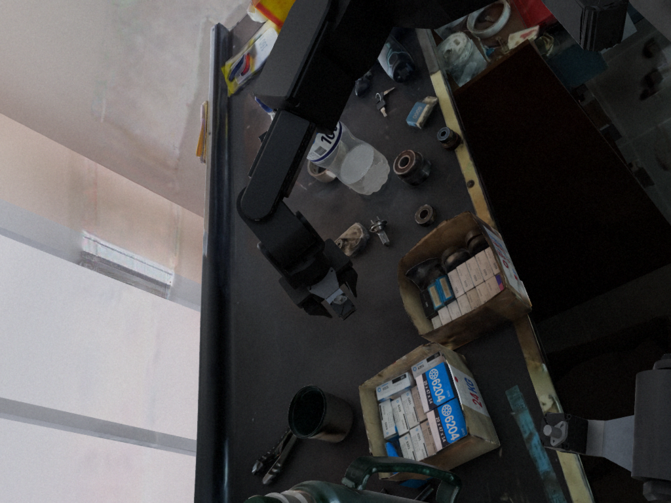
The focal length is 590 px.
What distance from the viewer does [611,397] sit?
3.992ft

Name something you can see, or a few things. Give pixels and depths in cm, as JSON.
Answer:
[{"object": "brown cardboard box", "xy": [460, 332], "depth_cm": 75.9}, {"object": "blue strip", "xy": [517, 405], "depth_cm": 70.9}]

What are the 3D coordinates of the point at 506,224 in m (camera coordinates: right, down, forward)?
(0.432, -0.067, 1.479)

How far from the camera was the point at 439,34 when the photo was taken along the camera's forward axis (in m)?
1.243

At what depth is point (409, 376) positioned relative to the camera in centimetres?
77.4

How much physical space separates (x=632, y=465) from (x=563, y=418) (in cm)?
10.3

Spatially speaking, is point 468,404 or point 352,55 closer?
point 468,404

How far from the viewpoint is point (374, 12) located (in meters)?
0.782

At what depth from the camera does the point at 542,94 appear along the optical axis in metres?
1.153

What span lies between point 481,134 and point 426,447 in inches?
28.50

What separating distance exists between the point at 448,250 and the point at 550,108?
53.7 centimetres

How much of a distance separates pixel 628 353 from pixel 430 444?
2.489 ft

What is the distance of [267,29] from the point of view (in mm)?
1592

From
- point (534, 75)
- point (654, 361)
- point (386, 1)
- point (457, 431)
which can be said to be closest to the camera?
point (457, 431)

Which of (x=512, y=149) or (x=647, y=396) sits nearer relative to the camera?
(x=647, y=396)

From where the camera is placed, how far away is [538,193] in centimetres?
139.3

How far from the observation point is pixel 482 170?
130.9cm

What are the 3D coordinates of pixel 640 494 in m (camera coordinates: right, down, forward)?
(0.657, 0.523, 1.265)
